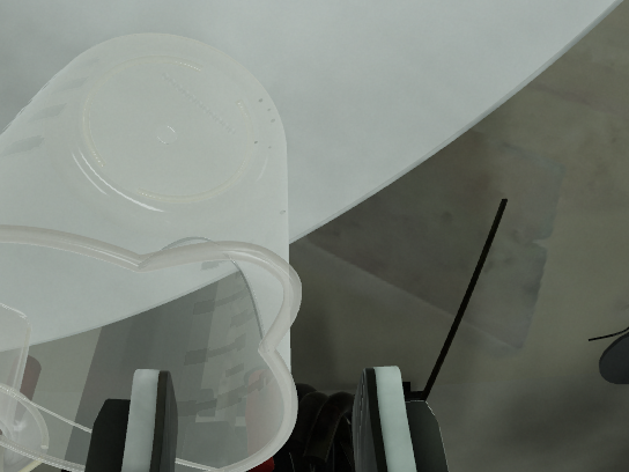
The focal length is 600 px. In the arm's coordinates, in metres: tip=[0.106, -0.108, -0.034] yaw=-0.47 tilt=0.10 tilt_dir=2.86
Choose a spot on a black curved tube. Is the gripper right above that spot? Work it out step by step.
Black curved tube: at (333, 405)
Spot straight below the gripper: (283, 213)
Offset right in the image ≈ 0.040 m
Offset up in the image ≈ -0.273 m
Image right, in the arm's axes = (cos(yaw), sin(yaw)) = (cos(-0.47), sin(-0.47)) = (0.892, -0.453)
Image up, in the arm's axes = (-sin(yaw), cos(yaw)) = (0.453, 0.892)
Move = offset right × image right + offset up × image up = 0.040 × (0.892, -0.453) + (-0.273) × (0.453, 0.892) = (-0.088, -0.262) m
New position = tip + move = (0.106, -0.108) + (-0.088, -0.262) = (0.018, -0.370) m
Length of the move = √((-0.088)² + (-0.262)²) = 0.276 m
Lined up (within 0.02 m)? 0.276 ≥ 0.02, so no
